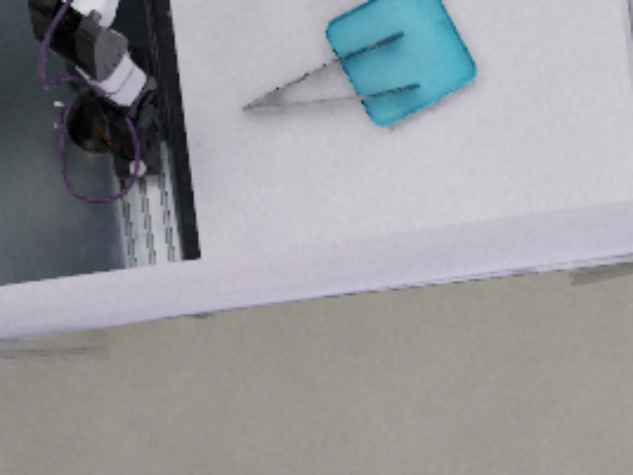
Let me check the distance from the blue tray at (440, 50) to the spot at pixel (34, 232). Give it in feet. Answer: 2.3 ft
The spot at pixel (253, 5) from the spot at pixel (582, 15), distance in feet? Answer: 1.7 ft
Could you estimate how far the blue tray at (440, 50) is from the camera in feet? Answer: 6.1 ft
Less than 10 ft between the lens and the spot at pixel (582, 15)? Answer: Yes
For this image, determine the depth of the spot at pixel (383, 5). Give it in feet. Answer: 6.1 ft
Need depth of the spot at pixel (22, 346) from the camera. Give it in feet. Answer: 6.1 ft
